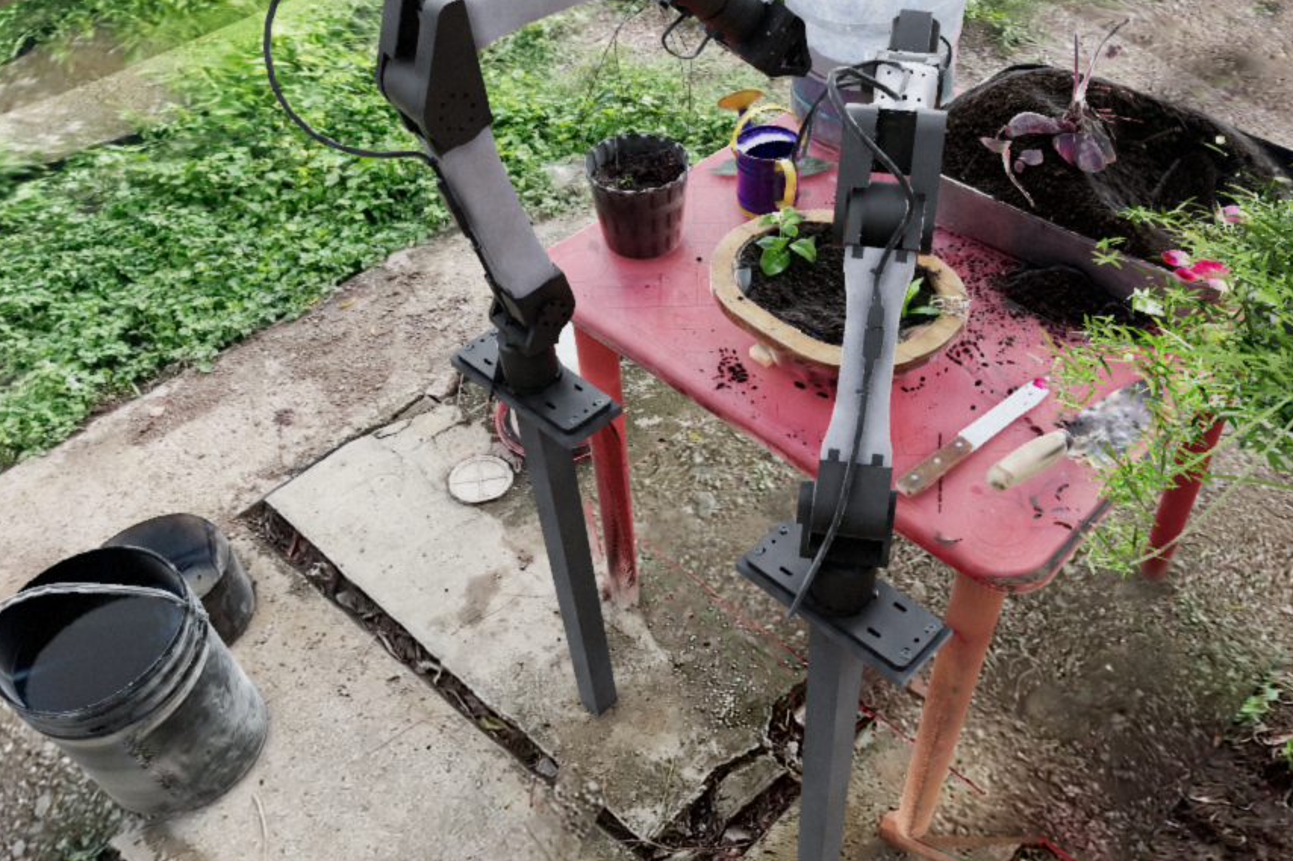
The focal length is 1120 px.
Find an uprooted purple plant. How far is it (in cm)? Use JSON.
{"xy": [1098, 144], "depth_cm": 139.5}
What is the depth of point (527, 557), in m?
2.02
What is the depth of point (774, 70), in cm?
119.0
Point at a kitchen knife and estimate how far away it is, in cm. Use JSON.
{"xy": [1000, 416], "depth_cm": 126.8}
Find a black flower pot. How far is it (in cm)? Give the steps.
Pixel: (624, 167)
Endpoints: (626, 258), (640, 133)
Size in pixels = √((640 − 626)² + (258 − 133)²) = 126 px
Actual size ≈ 16.3 cm
Distance from the camera = focal length × actual size ÷ size in pixels = 1120 × 16.3 ÷ 126 = 144.9 cm
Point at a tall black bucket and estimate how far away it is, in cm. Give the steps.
Pixel: (152, 675)
Endpoints: (45, 569), (203, 803)
Size in pixels = √((203 − 45)² + (803 − 569)²) = 282 px
Actual size ≈ 41.5 cm
Distance from the camera = focal length × actual size ÷ size in pixels = 1120 × 41.5 ÷ 282 = 164.8 cm
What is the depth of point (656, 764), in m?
1.75
